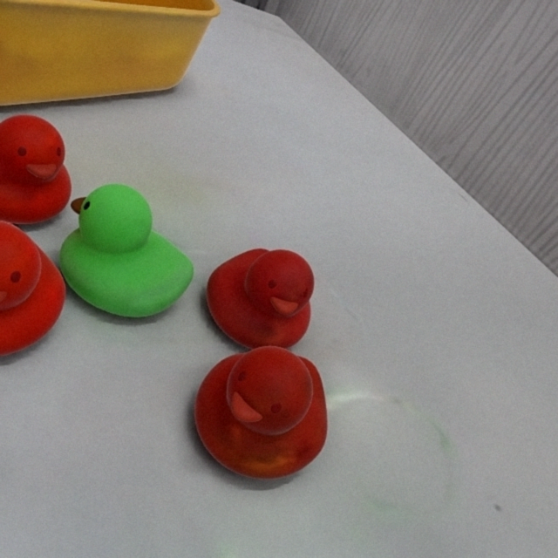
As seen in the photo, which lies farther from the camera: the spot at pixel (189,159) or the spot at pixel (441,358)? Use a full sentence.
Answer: For the spot at pixel (189,159) versus the spot at pixel (441,358), the deeper object is the spot at pixel (189,159).
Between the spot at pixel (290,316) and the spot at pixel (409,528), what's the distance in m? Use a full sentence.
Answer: The real-world distance between the spot at pixel (290,316) and the spot at pixel (409,528) is approximately 0.090 metres.
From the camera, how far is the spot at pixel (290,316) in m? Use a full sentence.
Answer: The spot at pixel (290,316) sits 0.223 metres from the camera.
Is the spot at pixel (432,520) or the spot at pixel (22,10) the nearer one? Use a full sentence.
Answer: From the camera's viewpoint, the closer of the spot at pixel (432,520) and the spot at pixel (22,10) is the spot at pixel (432,520).
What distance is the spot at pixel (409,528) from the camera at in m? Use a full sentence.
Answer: The range from the camera to the spot at pixel (409,528) is 0.193 metres.
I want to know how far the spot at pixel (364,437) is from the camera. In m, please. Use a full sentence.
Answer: From the viewpoint of this photo, the spot at pixel (364,437) is 0.218 metres away.
